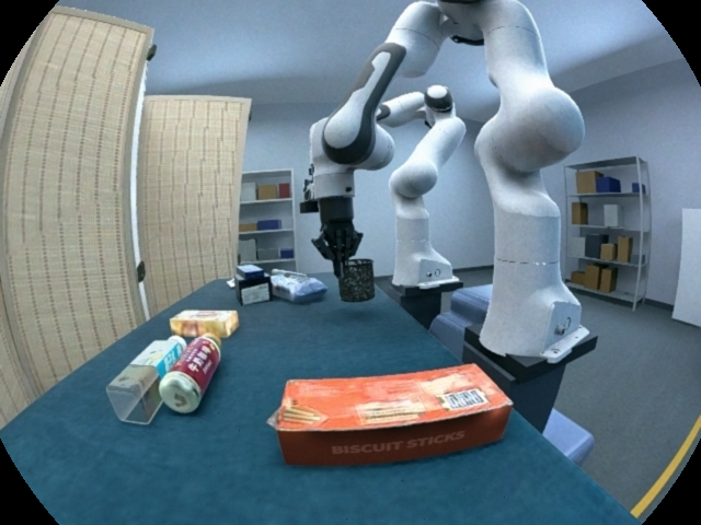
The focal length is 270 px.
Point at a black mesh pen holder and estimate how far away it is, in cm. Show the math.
Pixel: (346, 295)
Edges: (338, 280), (373, 280)
Apparent span = 373 - 338 = 35 px
Real span ≈ 7.8 cm
Distance = focal length × real span / apparent span = 270 × 7.8 / 35 = 60.2 cm
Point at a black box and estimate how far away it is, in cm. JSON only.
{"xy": [250, 289], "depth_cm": 75.0}
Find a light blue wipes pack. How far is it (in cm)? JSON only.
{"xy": [290, 290], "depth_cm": 74.8}
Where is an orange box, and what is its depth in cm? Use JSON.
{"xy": [445, 411], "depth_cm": 20.8}
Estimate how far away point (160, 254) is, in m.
1.05
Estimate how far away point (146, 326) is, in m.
0.55
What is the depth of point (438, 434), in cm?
20.0
